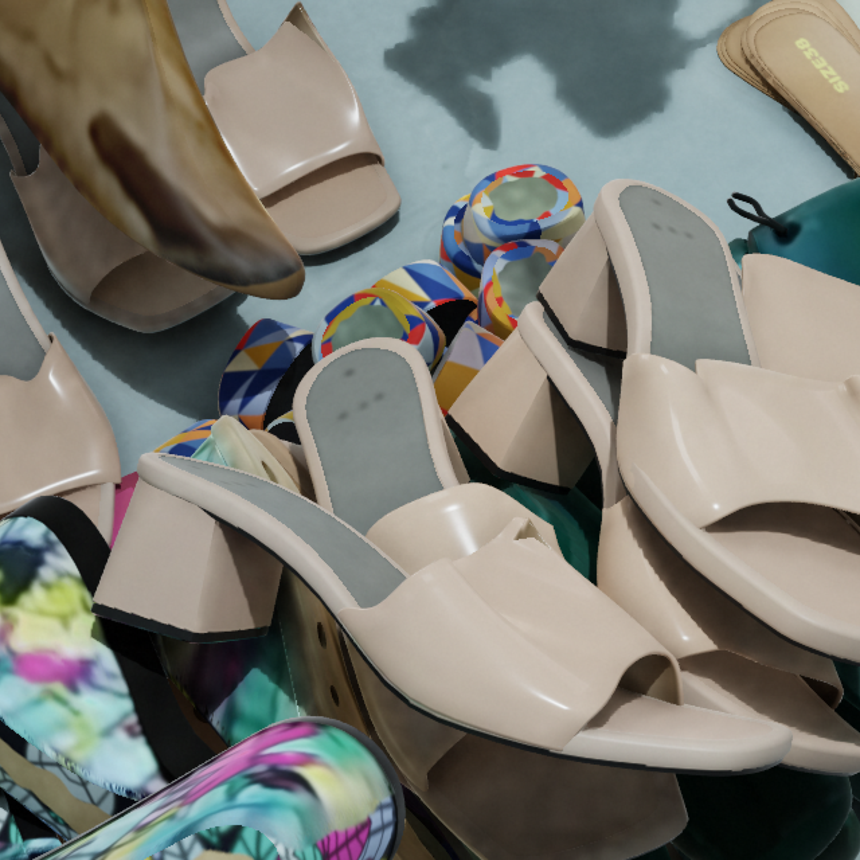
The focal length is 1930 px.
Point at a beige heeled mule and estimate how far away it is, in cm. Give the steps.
Position in the image: (183, 538)
Edge pixels: (127, 508), (682, 684)
Size in pixels = √((682 − 127)² + (684 − 508)²) = 582 px
Physical size ≈ 19.4 cm
Distance = focal length × physical size ÷ size in pixels = 1930 × 19.4 ÷ 582 = 64.3 cm
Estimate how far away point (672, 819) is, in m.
0.631
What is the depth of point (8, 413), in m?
0.977
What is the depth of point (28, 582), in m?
0.677
